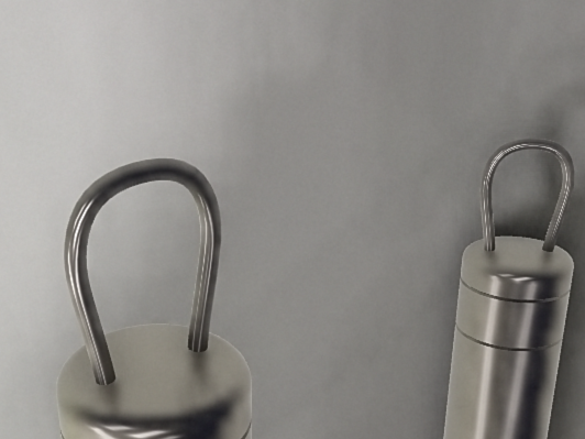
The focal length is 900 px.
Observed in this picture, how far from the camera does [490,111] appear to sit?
13.6 centimetres

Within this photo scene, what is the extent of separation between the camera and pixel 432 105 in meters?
0.135

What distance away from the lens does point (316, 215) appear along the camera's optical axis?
14.1cm

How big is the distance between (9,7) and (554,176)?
0.084m

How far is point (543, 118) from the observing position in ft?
0.448

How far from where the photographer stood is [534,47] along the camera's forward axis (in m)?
0.133

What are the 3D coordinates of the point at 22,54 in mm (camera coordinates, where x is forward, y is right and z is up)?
(132, -40, 24)

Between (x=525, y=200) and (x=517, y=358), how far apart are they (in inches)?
0.95

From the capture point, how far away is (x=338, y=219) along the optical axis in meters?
0.141

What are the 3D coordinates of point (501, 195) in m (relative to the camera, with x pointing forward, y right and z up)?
(0.140, 0.031, 0.003)

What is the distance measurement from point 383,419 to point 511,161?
0.157 ft

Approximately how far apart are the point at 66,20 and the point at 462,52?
0.186 feet

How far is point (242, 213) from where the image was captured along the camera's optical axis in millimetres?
141

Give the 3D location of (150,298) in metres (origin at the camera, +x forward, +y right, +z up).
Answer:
(0.145, -0.023, -0.013)

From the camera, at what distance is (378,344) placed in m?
0.149

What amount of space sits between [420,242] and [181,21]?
4.9 cm

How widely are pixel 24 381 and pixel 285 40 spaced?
0.236ft

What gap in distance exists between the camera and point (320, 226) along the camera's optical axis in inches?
5.57
